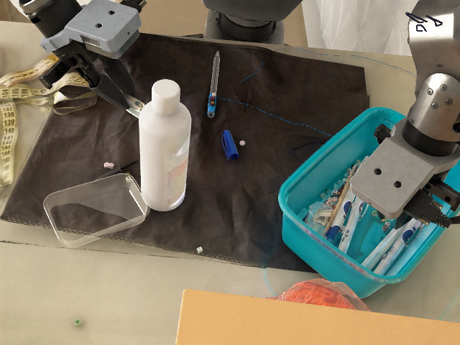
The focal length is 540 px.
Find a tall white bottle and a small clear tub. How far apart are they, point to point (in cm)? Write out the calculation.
Tall white bottle: pixel (159, 140), depth ≈ 49.3 cm
Small clear tub: pixel (120, 191), depth ≈ 60.0 cm
Offset in the image plane ≈ 7.7 cm
Depth offset = 60.0 − 49.3 = 10.7 cm
Total distance = √(offset in the image plane² + depth offset²) = √(7.7² + 10.7²) = 13.2 cm
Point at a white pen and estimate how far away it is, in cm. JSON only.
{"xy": [349, 231], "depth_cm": 58.5}
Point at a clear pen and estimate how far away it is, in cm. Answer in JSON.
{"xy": [212, 95], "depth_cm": 69.2}
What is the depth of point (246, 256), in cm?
57.0
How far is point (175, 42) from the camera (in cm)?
77.2
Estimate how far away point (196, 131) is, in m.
0.672
